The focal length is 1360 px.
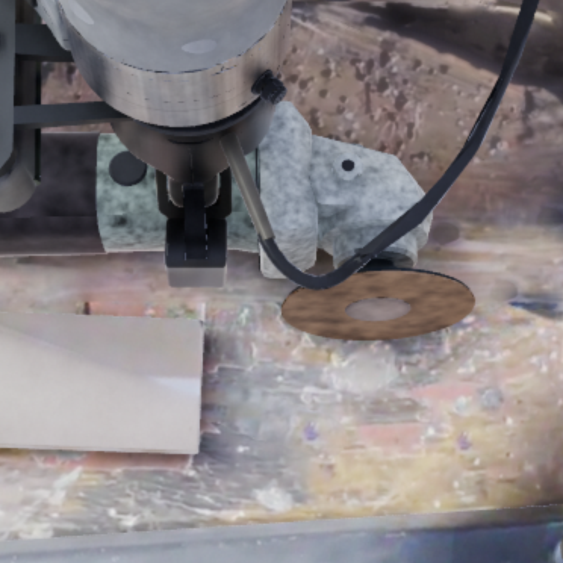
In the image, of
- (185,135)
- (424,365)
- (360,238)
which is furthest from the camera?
(424,365)

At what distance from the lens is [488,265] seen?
0.75 metres

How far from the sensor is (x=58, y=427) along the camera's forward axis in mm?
705

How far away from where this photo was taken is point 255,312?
0.74 metres

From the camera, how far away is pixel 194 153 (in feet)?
1.86

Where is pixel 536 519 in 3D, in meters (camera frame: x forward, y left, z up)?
(0.716, -0.135, -0.126)

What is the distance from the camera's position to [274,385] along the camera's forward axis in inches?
28.81

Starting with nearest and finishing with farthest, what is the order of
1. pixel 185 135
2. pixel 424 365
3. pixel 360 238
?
pixel 185 135, pixel 360 238, pixel 424 365

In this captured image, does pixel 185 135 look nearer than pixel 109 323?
Yes

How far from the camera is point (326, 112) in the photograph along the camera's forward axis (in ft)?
2.52

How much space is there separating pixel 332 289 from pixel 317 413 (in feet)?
0.30

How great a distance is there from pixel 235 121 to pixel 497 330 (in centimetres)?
25.5

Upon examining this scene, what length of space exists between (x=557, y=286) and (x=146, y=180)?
23.5cm

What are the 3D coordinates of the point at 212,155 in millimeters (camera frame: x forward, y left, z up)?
(573, 29, 53)

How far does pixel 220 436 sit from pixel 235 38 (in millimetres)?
295

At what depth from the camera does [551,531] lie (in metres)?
0.71

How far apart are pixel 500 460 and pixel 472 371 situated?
0.05m

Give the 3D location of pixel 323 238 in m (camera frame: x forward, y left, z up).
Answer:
(0.703, -0.021, 0.022)

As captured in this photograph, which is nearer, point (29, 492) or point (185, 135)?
point (185, 135)

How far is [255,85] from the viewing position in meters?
0.52

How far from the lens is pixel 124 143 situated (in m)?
0.59

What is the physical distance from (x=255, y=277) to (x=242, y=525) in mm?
134

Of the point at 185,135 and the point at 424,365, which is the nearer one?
the point at 185,135
